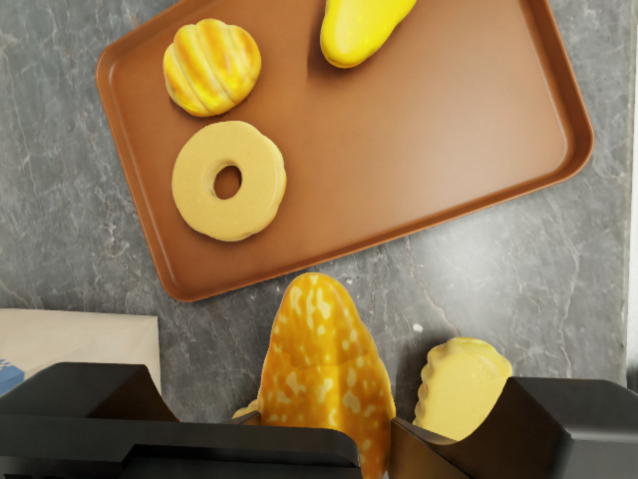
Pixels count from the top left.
In this image, which is closer: the ring shaped donut at (269,171) or pixel (107,227)?
A. pixel (107,227)
B. the ring shaped donut at (269,171)
=> B.
In this image, which is closer: pixel (359,408) or pixel (522,191)?
A. pixel (522,191)
B. pixel (359,408)
=> B.
In this image, which is closer: pixel (349,32) or pixel (200,310)?
A. pixel (349,32)
B. pixel (200,310)
=> A.
Give me the direct distance from the striped oval fake bread at (224,58) to pixel (302,139).
A. 2.3 centimetres
B. 4.4 centimetres
C. 8.5 centimetres
D. 1.2 centimetres
=> C.
